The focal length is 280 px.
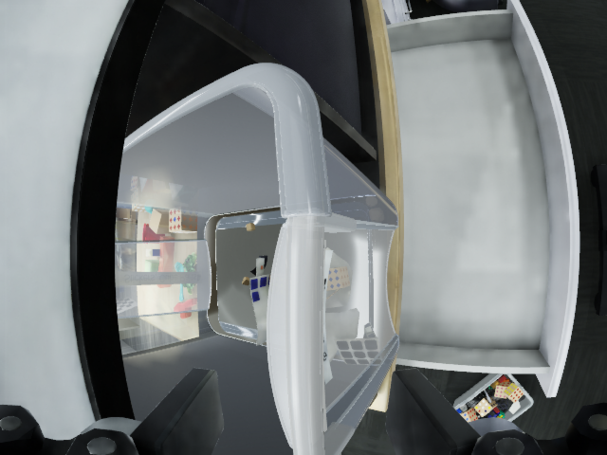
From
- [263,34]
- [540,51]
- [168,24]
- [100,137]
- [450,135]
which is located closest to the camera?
[100,137]

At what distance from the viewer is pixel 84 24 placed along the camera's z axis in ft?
0.222

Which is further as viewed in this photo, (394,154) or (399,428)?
(394,154)

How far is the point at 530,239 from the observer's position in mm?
404

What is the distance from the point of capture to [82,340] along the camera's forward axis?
7.4 centimetres

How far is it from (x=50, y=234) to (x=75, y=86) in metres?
0.056

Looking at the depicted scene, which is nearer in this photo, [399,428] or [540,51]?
[399,428]

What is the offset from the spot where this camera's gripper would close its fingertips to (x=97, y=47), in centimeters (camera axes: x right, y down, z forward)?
(-8.5, -12.5, 0.5)

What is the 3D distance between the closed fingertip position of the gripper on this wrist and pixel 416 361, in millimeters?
447

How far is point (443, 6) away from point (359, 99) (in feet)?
4.533

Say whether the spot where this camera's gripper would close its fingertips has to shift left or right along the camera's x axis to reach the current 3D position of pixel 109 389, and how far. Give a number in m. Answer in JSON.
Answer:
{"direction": "left", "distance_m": 0.076}

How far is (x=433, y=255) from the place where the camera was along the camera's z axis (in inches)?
19.98

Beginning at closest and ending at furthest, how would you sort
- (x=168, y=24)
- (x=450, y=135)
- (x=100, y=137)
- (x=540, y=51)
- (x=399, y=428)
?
(x=399, y=428) → (x=100, y=137) → (x=168, y=24) → (x=540, y=51) → (x=450, y=135)

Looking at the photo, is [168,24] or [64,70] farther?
[168,24]

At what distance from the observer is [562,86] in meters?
0.780

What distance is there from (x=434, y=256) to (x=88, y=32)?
57.4 centimetres

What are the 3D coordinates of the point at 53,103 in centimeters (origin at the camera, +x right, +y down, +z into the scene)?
(-9.1, -4.5, 6.5)

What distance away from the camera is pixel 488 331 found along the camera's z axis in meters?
0.433

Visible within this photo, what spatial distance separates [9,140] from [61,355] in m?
0.078

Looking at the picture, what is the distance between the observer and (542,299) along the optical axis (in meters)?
0.381

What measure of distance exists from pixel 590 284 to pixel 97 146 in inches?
57.86

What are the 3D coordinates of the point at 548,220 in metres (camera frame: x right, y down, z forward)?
(0.463, -0.013, 0.384)

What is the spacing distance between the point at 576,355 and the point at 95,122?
1.547 metres

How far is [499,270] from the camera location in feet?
1.427

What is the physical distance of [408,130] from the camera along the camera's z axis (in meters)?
0.546

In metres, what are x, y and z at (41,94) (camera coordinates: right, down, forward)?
(-0.094, -0.048, 0.060)

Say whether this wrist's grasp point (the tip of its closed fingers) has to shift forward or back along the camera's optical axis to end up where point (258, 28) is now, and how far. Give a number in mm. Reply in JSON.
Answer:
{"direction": "forward", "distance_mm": 118}
